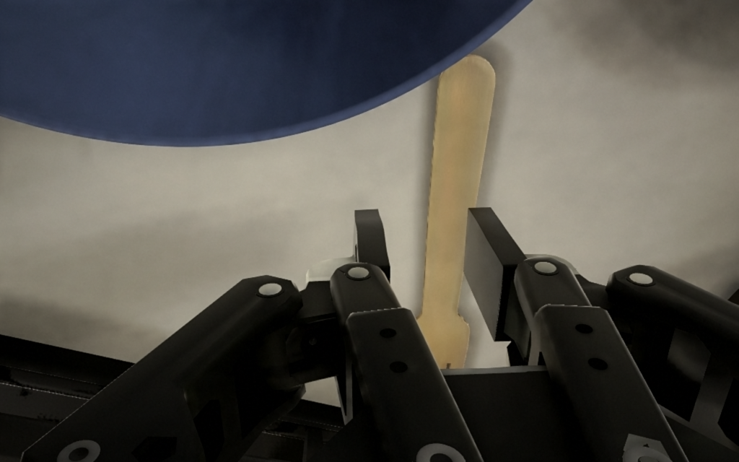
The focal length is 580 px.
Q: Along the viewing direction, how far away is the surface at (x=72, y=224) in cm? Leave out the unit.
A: 20.1
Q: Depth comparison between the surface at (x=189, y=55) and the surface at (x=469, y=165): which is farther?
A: surface at (x=469, y=165)
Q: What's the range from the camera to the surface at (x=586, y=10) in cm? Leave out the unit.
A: 16.9
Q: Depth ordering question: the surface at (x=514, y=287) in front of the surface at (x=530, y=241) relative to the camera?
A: Yes
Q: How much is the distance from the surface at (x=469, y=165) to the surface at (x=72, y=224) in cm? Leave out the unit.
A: 13.9
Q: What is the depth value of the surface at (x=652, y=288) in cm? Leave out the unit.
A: 11.7
